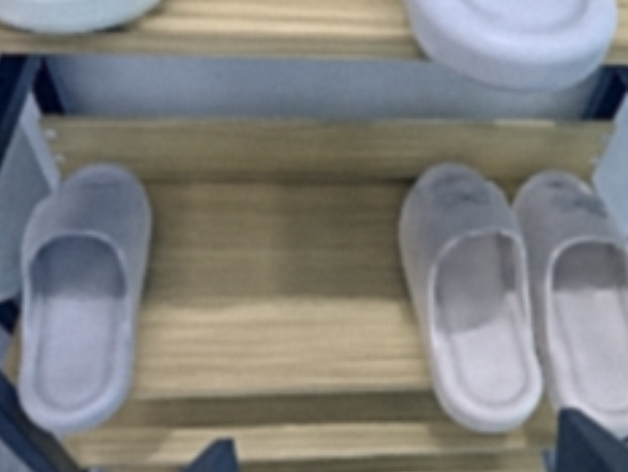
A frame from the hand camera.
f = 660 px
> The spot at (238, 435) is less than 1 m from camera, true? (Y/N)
Y
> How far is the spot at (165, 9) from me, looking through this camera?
Around 0.297 m
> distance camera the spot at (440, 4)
Around 0.258 m
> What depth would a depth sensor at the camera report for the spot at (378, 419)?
Around 0.763 m
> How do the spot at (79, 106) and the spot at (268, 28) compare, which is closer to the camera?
The spot at (268, 28)
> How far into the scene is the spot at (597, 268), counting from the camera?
Around 0.633 m
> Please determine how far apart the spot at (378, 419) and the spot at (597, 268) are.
Around 0.297 m
